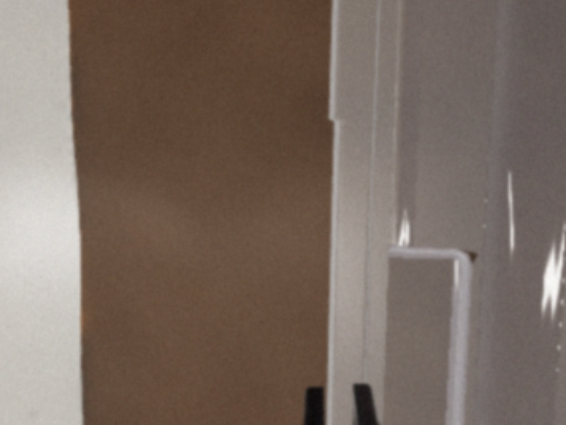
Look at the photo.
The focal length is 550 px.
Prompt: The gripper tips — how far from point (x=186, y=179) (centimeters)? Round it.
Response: 24 centimetres

